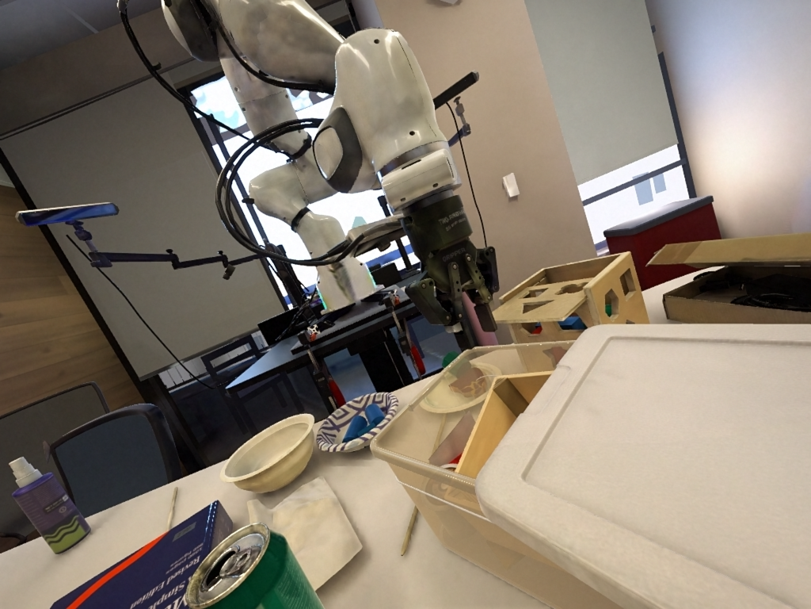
How long is the spray bottle at x=48, y=497 in actual size, in cm? No need to be exact. Around 14 cm
